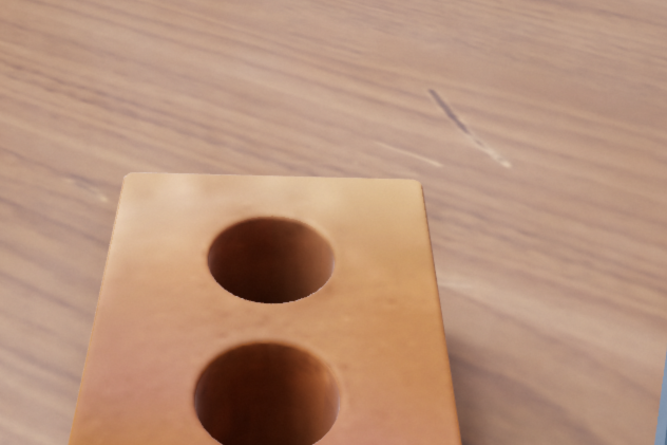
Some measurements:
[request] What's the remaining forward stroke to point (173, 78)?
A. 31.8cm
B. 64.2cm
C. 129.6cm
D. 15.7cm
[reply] D
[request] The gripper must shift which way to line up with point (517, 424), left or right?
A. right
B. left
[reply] A
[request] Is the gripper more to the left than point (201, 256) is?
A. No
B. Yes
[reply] A
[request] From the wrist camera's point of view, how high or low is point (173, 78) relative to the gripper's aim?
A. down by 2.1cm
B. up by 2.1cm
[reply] B
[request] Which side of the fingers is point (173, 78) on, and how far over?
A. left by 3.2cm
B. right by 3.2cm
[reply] A
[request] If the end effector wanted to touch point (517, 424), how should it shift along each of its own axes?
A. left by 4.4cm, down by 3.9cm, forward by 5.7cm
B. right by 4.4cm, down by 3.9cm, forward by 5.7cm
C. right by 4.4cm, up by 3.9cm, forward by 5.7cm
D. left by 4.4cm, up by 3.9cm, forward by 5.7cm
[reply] B
